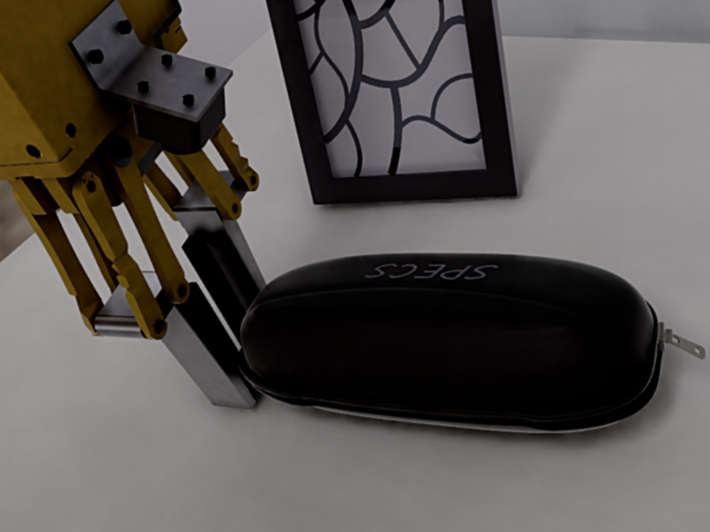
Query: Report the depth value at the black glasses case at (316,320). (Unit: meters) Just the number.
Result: 0.32
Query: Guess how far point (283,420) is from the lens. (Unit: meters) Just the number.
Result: 0.36
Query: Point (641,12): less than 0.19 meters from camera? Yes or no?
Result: No.
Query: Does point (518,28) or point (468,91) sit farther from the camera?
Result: point (518,28)
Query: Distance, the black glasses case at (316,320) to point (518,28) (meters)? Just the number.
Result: 0.30
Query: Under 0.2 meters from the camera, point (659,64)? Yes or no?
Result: No.
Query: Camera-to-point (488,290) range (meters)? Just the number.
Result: 0.30
